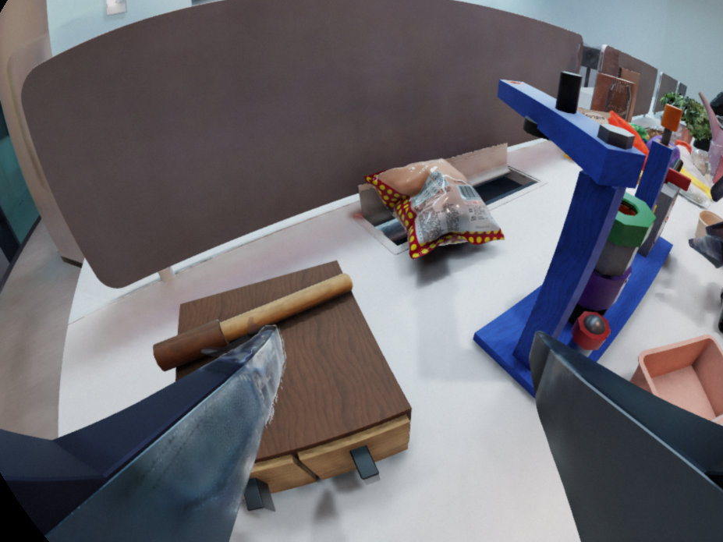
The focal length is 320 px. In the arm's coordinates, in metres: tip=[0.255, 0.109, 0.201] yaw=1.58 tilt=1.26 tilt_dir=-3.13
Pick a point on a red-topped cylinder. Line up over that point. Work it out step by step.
Red-topped cylinder: pixel (584, 334)
Going straight down, the gripper lands at: (401, 484)
Offset right in the image ≈ 0.157 m
Offset up in the image ≈ 0.095 m
Image right, in the arm's axes = (cos(yaw), sin(yaw)) = (cos(1.58), sin(1.58)) = (-0.009, 1.000)
Image up, in the arm's axes = (-sin(yaw), cos(yaw)) = (-1.000, -0.009)
Move = offset right * image right + offset up * image up = 0.157 * (-0.009, 1.000) + 0.095 * (-1.000, -0.009) = (-0.096, 0.156) m
Target = tip + move = (0.255, 0.109) + (-0.096, 0.156) = (0.159, 0.265) m
Length of the move = sqrt((-0.096)^2 + 0.156^2) = 0.183 m
Already lined up (within 0.02 m)? 0.183 >= 0.02, so no
